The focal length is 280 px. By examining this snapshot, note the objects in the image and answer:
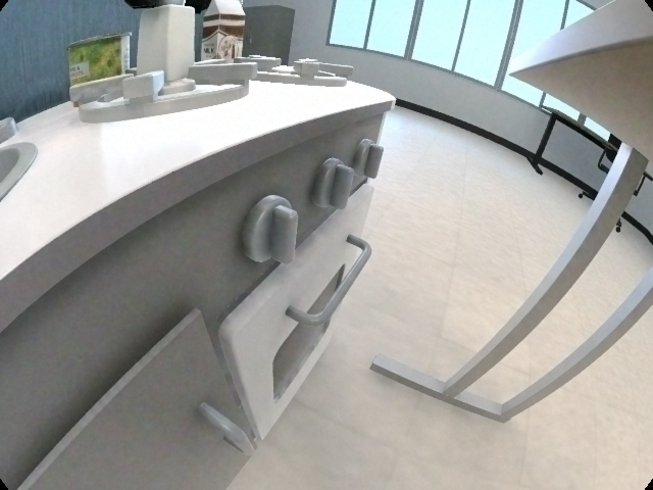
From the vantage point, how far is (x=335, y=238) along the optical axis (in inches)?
9.58

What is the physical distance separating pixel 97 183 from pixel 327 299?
1.019 ft

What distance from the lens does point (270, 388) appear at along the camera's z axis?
25.9cm

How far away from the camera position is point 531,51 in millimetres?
125

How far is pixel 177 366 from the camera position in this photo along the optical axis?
0.326ft

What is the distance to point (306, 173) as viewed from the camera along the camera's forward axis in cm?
16.9

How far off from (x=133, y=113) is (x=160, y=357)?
0.122m

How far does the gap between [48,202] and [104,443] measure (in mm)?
92

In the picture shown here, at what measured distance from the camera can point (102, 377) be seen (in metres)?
0.073

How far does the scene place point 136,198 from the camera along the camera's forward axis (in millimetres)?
63

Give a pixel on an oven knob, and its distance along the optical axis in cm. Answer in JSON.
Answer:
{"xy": [266, 219], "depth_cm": 13.2}

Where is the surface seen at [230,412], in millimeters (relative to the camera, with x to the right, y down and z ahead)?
(-75, 130, 178)

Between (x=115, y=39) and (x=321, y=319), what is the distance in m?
0.290

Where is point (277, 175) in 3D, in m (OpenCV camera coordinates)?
(-0.026, -0.036, 0.140)

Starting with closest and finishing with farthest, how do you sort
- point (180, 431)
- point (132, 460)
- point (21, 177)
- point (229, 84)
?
point (21, 177), point (132, 460), point (180, 431), point (229, 84)

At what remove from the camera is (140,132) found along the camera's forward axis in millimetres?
96

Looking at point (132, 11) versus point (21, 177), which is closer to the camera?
point (21, 177)

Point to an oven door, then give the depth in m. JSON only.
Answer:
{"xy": [305, 322], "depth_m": 0.198}

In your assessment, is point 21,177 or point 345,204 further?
point 345,204
